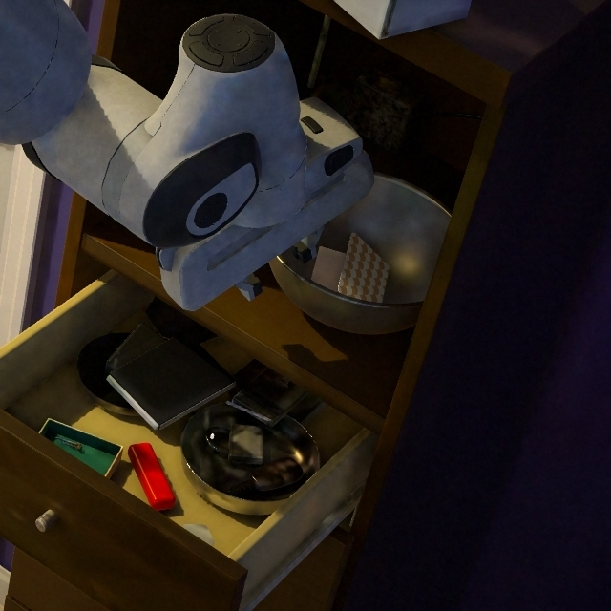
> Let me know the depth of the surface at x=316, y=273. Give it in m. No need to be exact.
1.8
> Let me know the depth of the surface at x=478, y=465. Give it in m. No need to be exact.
2.0
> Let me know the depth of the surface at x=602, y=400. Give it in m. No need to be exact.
2.0
